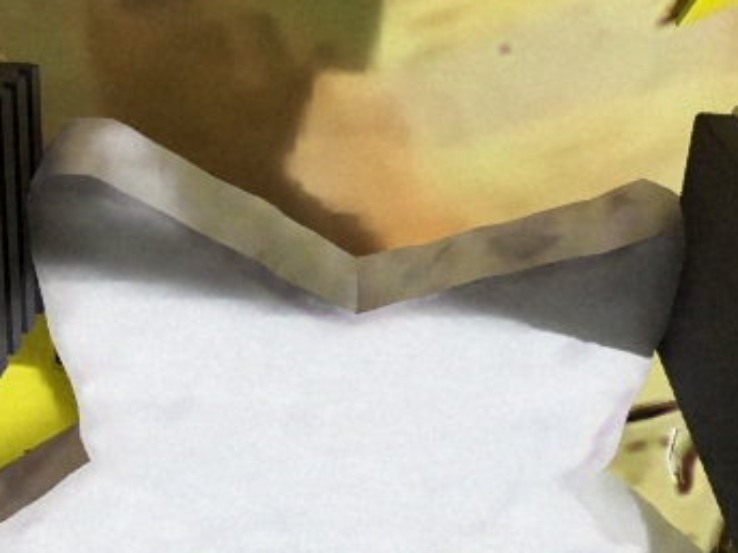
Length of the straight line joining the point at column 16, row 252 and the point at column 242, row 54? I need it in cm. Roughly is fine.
7 cm.
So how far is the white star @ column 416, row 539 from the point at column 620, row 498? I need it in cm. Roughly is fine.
2 cm.
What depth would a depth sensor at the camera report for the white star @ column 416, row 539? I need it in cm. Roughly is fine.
12 cm.
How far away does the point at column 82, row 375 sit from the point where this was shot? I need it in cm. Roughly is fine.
11 cm.
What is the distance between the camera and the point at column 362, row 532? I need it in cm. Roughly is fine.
12 cm.
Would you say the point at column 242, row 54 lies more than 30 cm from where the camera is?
No.
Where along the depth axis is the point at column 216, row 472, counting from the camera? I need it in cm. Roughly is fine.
12 cm.
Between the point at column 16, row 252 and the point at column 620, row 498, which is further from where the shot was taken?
The point at column 620, row 498.
